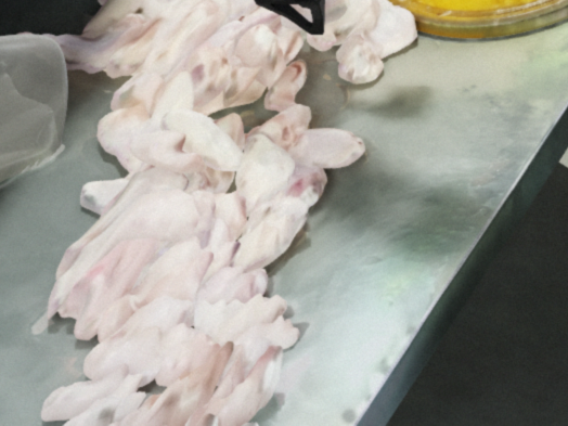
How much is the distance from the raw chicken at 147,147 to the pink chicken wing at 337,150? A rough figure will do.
0.2 m
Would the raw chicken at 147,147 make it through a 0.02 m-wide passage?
No
